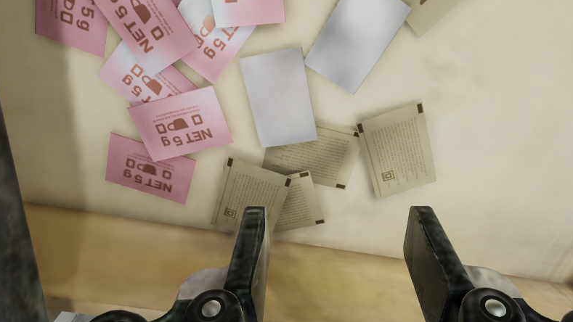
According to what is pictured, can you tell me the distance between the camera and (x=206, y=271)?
0.092 metres

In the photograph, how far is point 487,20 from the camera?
0.199 m

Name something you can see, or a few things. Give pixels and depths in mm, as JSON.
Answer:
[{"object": "white packet", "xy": [283, 80], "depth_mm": 215}, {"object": "pink packet", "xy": [146, 7], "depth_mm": 201}, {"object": "beige packet", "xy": [402, 150], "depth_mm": 230}]

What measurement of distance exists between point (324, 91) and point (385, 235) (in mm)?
125

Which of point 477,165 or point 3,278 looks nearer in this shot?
point 3,278

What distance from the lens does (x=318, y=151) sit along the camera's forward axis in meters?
0.236

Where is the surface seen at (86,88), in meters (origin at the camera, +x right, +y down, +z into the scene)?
(-0.126, -0.045, 0.232)

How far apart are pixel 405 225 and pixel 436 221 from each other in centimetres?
16.9

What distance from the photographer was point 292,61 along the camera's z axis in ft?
0.693

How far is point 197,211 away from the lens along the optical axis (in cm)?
26.7

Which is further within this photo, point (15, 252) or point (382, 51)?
point (382, 51)

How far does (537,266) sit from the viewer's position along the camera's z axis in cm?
27.2

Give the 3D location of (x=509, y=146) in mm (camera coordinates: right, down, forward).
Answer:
(154, -10, 230)

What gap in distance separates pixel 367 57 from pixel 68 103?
0.192m

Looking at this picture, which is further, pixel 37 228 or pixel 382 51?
pixel 37 228

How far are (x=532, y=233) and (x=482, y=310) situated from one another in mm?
243

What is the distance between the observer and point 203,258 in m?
0.244

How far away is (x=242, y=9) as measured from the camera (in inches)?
7.71
